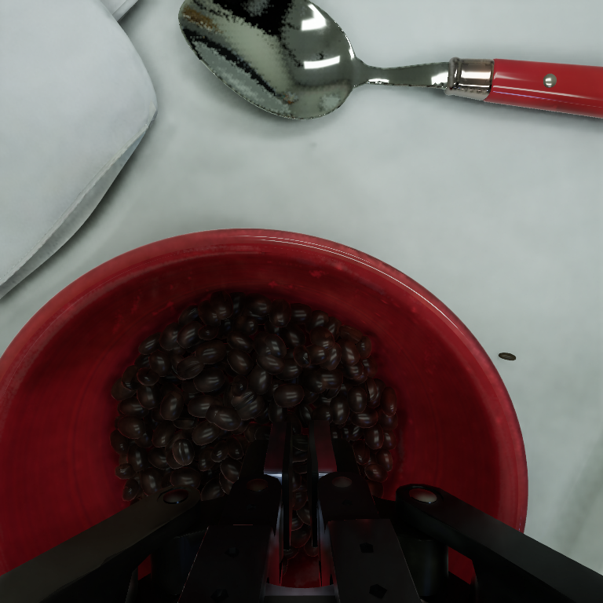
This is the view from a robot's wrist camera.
Q1. Is the red handled spoon at (308, 46) more than 10 cm from where the picture was taken? (yes/no)
A1. Yes

Q2. How much distance separates the camera from point (503, 508)? In centimetres, please. Roughly is fine.
A2. 13

Q3. Which is further off, point (473, 247) or point (152, 513)?
A3. point (473, 247)

Q4. I need to know if point (322, 563) is closer than 20 cm to the camera. (yes/no)
A4. Yes

Q5. distance from camera to point (89, 301)? In centimetres, please. Roughly is fine.
A5. 12

Q6. please estimate depth for point (191, 313)
In centimetres, please. Roughly is fine.
A6. 15

Q7. the camera and point (86, 213) less than 30 cm apart? (yes/no)
A7. Yes

Q8. In the actual world, the red handled spoon at (308, 46) is how far from point (473, 247)? In centimetres, please. Roughly is fine.
A8. 10

